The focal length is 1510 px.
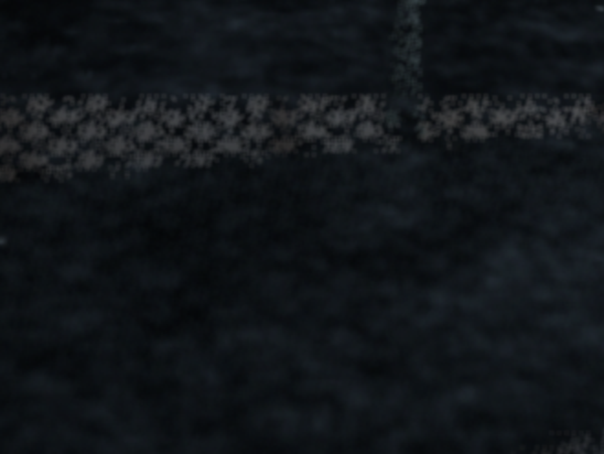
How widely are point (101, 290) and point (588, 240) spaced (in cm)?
2.6

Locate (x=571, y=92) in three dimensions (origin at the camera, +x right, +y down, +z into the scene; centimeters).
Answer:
(1.6, -0.8, 9.1)

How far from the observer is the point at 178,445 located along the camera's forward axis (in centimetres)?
7.0

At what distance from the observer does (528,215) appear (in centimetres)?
8.3

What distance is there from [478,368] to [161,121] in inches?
0.98

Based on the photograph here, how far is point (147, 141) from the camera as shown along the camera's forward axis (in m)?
0.086

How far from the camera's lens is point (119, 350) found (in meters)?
0.075

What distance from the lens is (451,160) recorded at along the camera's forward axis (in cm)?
8.6

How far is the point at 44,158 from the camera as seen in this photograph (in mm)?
85

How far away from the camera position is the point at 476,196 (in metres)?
0.084

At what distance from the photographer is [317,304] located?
0.253 ft

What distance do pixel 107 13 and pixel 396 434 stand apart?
0.037m

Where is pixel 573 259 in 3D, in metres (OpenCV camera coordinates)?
(0.014, 0.002, 0.080)

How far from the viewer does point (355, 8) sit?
0.096 m

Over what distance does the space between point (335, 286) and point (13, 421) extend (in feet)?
0.059

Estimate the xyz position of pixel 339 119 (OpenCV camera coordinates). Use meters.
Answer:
(0.002, -0.006, 0.088)
